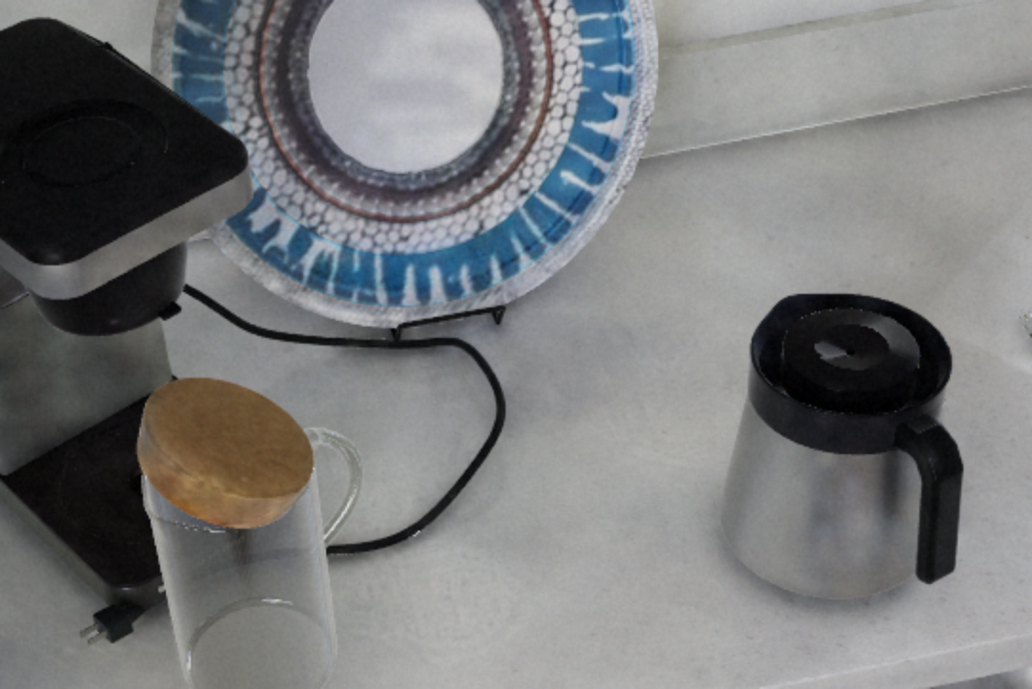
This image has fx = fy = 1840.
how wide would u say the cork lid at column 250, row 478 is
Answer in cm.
11.1
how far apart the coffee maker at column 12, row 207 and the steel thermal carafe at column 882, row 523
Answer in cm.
62.5
